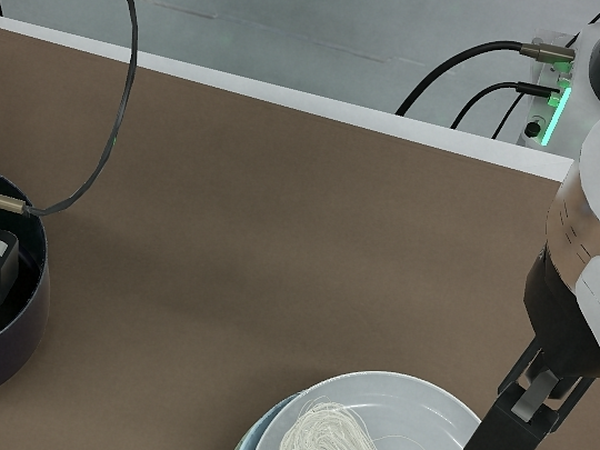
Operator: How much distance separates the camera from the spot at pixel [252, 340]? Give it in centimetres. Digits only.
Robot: 85.0
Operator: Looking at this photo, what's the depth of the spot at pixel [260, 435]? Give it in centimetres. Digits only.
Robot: 75.5
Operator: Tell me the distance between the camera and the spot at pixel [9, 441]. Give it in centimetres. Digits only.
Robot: 78.0
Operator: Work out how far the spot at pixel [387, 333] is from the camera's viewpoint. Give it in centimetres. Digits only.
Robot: 86.8
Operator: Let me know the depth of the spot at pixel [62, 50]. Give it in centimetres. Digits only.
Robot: 99.2
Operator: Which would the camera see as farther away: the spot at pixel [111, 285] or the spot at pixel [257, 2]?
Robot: spot at pixel [257, 2]
